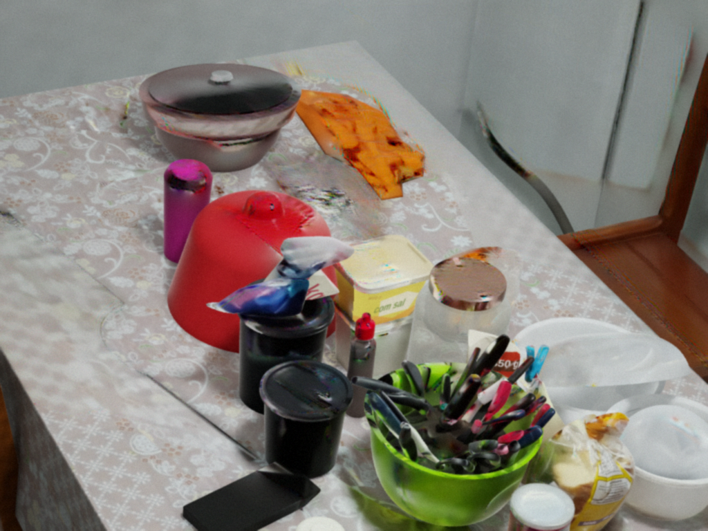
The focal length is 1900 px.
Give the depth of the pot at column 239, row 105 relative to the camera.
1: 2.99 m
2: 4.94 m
1: 2.99 m
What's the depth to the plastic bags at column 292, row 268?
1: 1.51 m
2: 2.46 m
2: 2.46 m
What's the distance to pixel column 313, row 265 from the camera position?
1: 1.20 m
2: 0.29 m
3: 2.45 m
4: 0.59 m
3: 2.45 m
